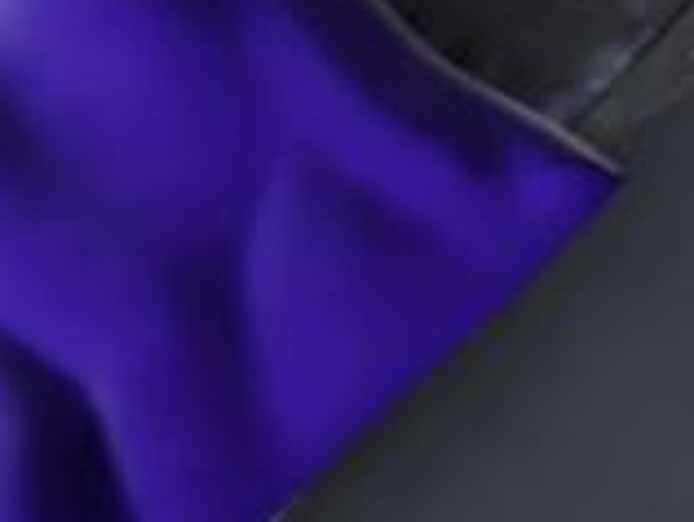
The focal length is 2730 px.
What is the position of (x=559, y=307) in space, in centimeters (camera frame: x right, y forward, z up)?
(4.2, 55.1, -0.9)

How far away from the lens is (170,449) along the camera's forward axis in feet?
1.638

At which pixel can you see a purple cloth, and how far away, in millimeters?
(59, 130), 559 millimeters

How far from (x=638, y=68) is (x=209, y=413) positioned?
0.343 feet

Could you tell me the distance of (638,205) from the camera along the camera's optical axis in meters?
0.550

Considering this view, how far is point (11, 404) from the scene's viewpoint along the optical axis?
0.522m

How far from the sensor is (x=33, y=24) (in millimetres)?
574

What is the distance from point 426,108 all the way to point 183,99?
0.173 feet

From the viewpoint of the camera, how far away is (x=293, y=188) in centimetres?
52.3

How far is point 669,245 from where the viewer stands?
562 mm

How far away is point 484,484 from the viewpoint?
1.850 feet

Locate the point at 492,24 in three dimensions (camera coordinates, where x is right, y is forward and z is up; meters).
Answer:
(0.029, 0.538, 0.046)

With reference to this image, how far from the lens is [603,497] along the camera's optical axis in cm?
59.1
